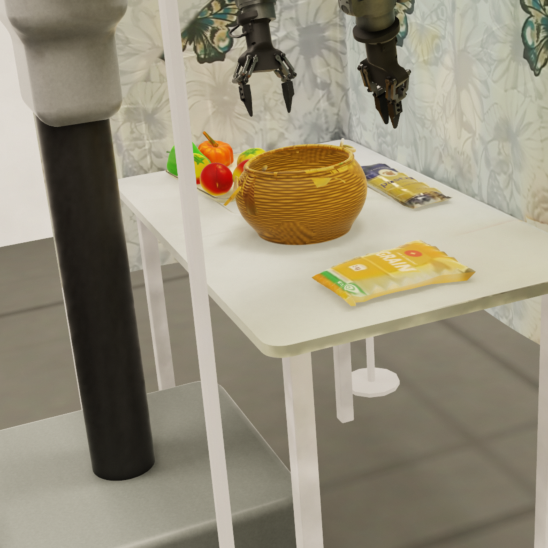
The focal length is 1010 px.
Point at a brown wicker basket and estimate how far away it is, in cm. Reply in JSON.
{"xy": [311, 204], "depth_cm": 176.0}
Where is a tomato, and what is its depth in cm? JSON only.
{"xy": [221, 184], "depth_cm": 210.1}
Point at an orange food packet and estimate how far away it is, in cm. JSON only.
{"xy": [354, 272], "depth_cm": 160.3}
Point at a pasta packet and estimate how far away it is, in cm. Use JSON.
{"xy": [408, 187], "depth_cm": 202.2}
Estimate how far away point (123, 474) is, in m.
2.018
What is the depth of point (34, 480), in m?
2.046
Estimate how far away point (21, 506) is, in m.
1.962
